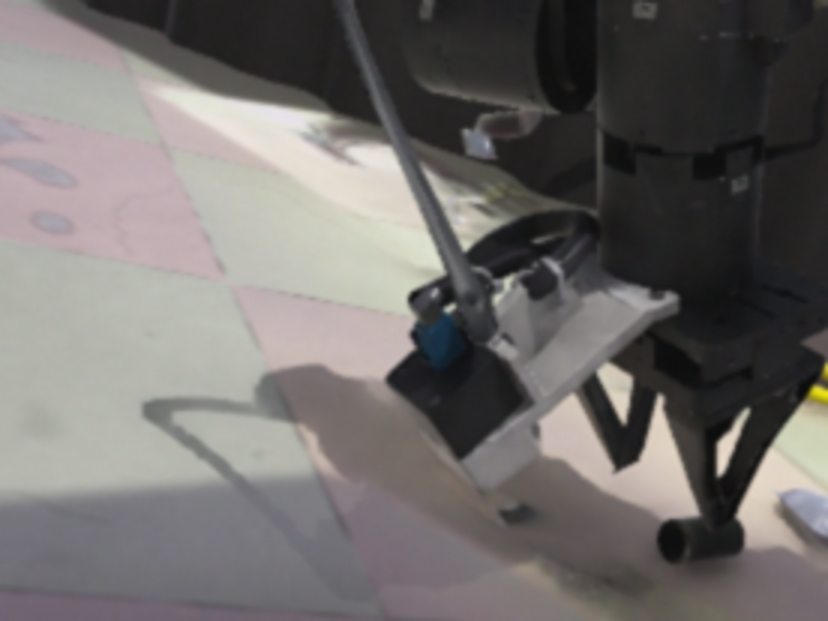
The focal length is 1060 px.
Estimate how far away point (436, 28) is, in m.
0.370
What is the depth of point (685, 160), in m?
0.339
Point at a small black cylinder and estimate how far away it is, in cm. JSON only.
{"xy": [676, 547], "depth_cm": 44.5}
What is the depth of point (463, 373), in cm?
32.9
